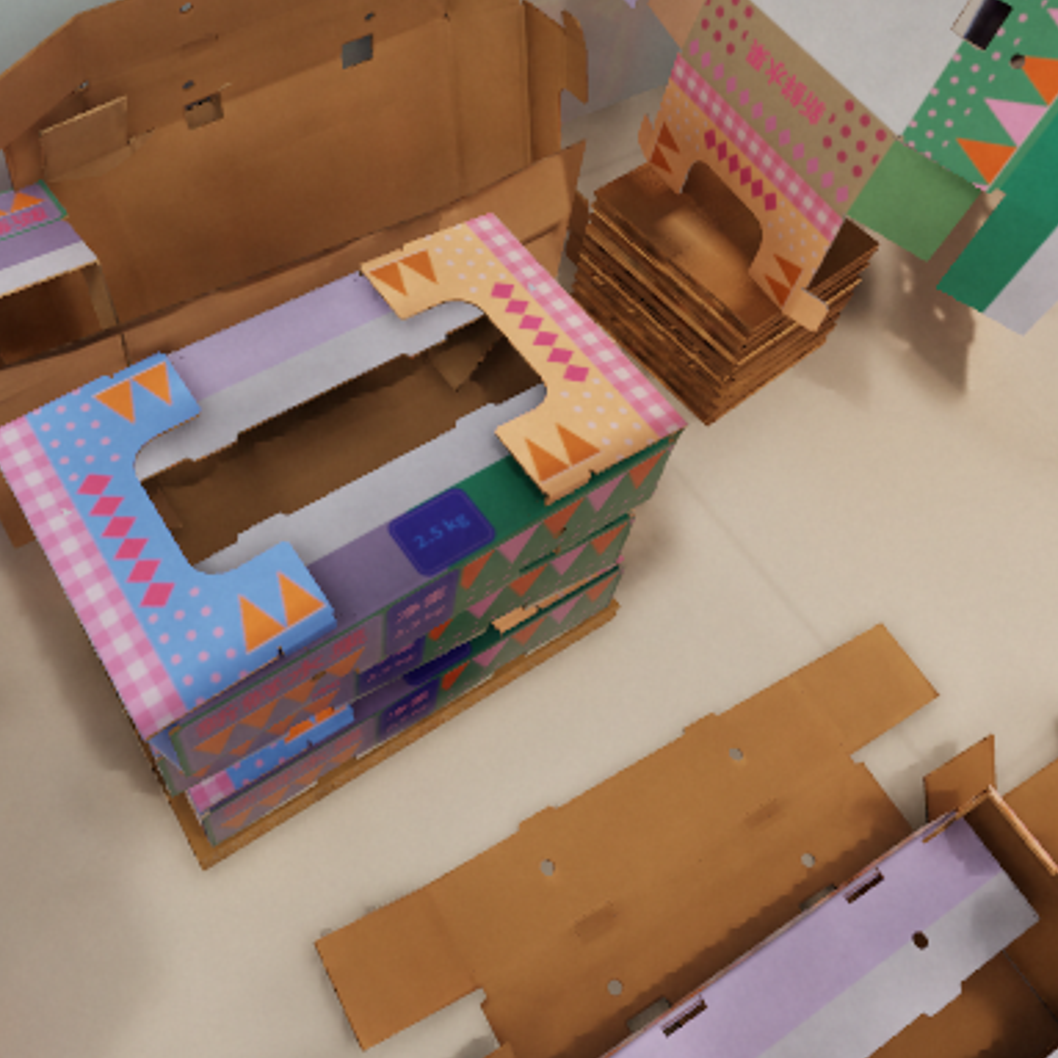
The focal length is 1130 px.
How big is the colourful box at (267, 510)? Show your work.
Physical span ≈ 41.7 cm
Edge pixels: (75, 612), (604, 334)
Apparent span = √((604 − 75)² + (612 − 334)²) = 598 px
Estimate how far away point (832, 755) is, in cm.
100.0
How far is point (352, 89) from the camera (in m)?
1.16
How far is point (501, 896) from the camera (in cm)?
90.7
